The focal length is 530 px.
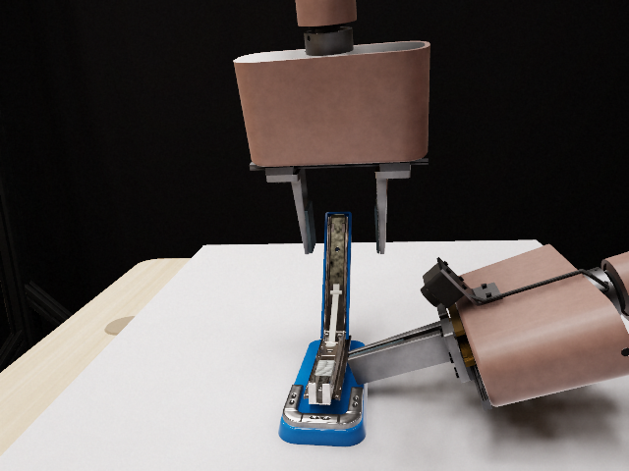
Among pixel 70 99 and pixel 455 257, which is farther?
pixel 70 99

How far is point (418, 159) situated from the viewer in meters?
0.41

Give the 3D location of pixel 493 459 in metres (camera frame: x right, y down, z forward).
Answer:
(0.110, 0.138, 0.326)

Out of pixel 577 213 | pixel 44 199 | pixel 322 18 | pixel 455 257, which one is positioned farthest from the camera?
pixel 44 199

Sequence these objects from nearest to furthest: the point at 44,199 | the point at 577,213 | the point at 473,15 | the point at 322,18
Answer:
the point at 322,18 → the point at 473,15 → the point at 577,213 → the point at 44,199

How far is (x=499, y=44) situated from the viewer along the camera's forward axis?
1453mm

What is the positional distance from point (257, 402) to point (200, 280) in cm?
30.0

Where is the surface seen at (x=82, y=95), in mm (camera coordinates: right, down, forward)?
(-676, -407, 1542)

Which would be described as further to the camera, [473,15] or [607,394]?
[473,15]

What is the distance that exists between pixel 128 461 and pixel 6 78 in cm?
159.2

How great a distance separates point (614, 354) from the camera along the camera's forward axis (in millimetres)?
295

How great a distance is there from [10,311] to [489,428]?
1466 mm

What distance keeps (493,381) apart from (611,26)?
4.756 ft

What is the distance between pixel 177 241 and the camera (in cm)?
166.0

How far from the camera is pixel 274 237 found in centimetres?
165.1

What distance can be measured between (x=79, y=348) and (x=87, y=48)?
1208mm

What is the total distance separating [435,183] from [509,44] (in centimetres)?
42.5

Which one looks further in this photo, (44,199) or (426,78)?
(44,199)

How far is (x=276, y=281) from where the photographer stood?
65.5 centimetres

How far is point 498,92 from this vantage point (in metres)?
1.48

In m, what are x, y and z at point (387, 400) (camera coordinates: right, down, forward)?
(0.054, 0.123, 0.393)

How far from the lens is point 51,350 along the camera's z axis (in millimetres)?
543

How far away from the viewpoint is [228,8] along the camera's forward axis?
1.48 metres
